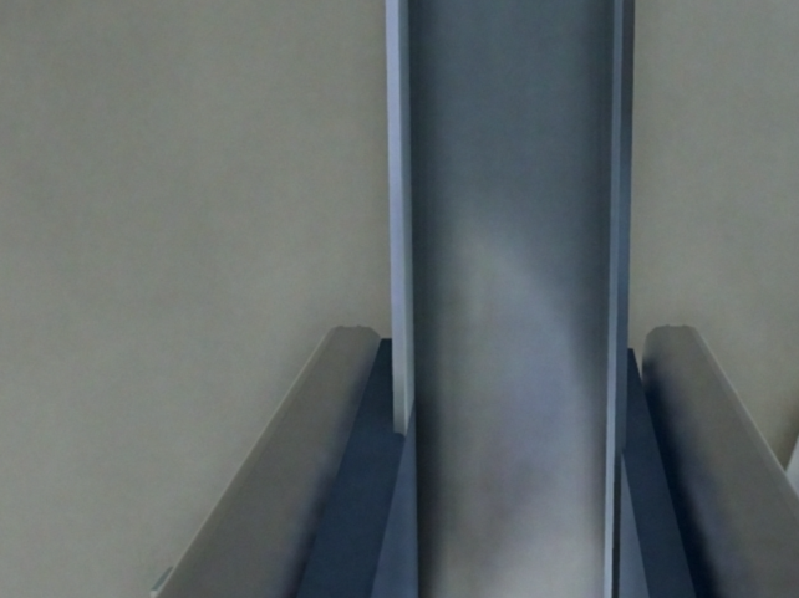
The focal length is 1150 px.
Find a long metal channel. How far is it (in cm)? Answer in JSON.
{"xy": [469, 286], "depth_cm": 6.6}
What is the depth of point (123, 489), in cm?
12.2
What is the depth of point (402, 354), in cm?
6.1
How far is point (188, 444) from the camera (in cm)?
12.0
